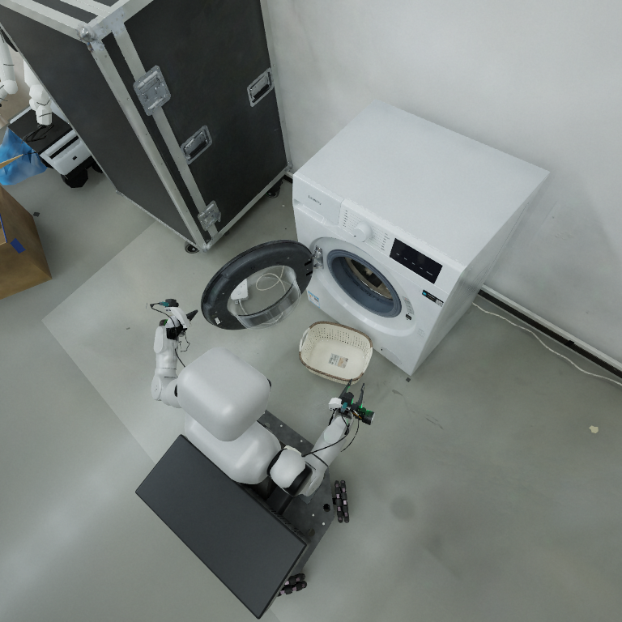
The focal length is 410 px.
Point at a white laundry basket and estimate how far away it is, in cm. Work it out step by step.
Position in the image: (338, 364)
Edge pixels: (300, 339), (368, 363)
Size in the image = sqrt((368 - 300)**2 + (363 - 339)**2) = 72 px
True size ~ 30.2 cm
Depth = focal length * true size / size in the image = 410 * 30.2 / 72 = 172.0 cm
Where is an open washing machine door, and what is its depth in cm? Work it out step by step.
Position in the image: (269, 277)
Edge pixels: (208, 322), (311, 253)
Size in the image = sqrt((311 - 208)**2 + (322 - 253)**2) = 124 px
True size ~ 47.0 cm
Depth = focal length * true size / size in the image = 410 * 47.0 / 124 = 155.4 cm
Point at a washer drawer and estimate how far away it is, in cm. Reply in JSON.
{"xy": [328, 203], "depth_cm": 126.5}
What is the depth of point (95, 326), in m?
2.230
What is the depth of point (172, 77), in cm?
144.6
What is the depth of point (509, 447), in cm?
159.9
